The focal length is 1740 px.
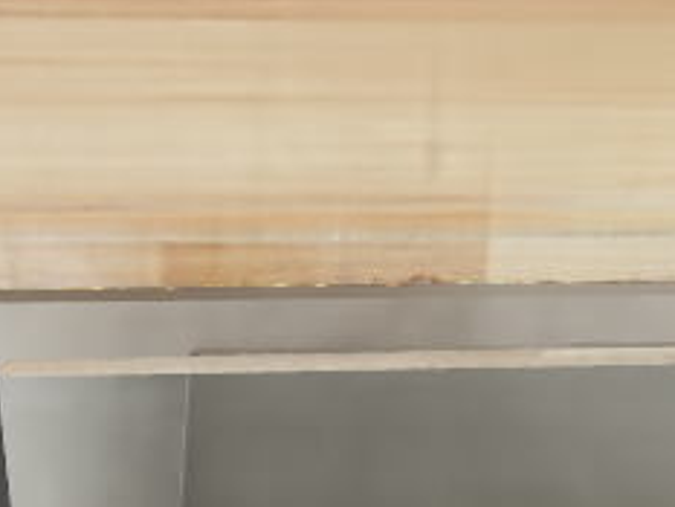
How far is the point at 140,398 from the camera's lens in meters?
0.695

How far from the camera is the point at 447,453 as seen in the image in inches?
24.12

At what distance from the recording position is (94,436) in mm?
701

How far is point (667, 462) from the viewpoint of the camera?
1.996 ft

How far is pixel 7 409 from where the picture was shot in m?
0.694

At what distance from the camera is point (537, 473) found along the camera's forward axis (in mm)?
601

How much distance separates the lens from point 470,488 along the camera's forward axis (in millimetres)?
592

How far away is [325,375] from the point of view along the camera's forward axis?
664 millimetres

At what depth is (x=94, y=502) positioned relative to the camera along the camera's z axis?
71.4 centimetres
